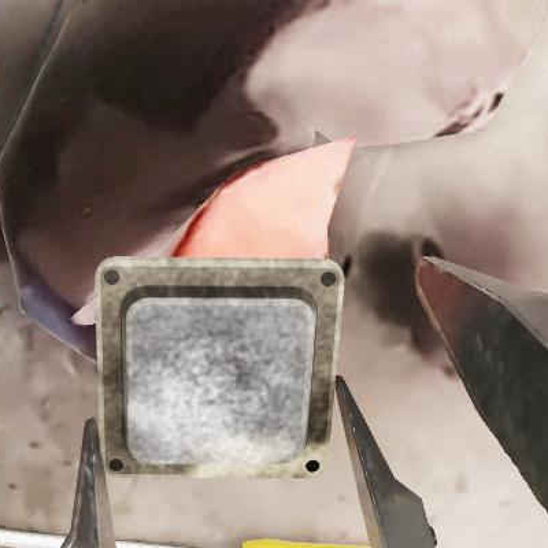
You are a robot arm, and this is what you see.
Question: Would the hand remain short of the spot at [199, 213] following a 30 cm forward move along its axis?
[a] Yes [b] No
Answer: [b]

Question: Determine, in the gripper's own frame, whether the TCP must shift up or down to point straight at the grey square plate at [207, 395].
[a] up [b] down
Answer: [b]

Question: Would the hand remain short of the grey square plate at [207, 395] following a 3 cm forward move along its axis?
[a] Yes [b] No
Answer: [b]

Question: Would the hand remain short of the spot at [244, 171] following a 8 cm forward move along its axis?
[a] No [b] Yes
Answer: [b]

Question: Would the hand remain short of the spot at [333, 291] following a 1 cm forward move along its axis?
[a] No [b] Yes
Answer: [b]

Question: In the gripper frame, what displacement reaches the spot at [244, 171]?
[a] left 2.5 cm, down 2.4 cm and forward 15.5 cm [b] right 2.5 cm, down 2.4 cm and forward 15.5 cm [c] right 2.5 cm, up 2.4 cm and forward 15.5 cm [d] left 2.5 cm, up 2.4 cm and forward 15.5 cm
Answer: [b]

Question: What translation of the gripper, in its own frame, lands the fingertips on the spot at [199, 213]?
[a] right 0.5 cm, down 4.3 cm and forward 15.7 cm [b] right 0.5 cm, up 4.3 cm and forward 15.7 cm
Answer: [a]

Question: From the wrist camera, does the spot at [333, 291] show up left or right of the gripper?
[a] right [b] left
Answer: [a]

